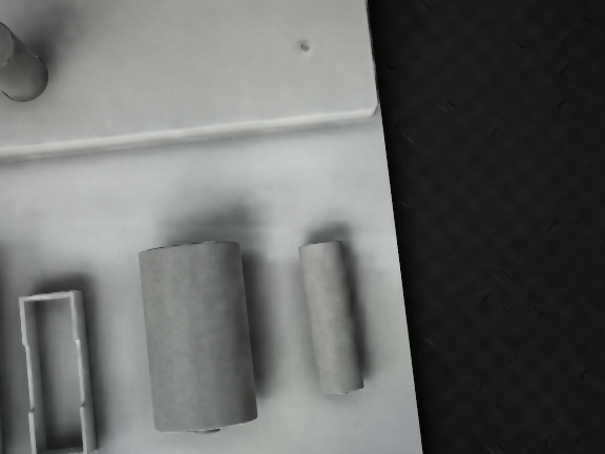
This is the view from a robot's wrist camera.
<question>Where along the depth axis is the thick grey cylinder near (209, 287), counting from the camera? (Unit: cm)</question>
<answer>27 centimetres, roughly.</answer>
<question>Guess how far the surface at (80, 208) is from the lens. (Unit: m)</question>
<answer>The camera is 0.31 metres from the surface at (80, 208).</answer>
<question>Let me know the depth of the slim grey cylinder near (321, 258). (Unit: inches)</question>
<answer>About 12 inches.</answer>
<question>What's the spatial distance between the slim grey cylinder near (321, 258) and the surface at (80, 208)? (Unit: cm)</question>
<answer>It comes to 9 centimetres.</answer>
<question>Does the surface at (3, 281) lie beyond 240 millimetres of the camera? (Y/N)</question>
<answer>Y</answer>
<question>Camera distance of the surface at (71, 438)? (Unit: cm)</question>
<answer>The camera is 30 centimetres from the surface at (71, 438).</answer>
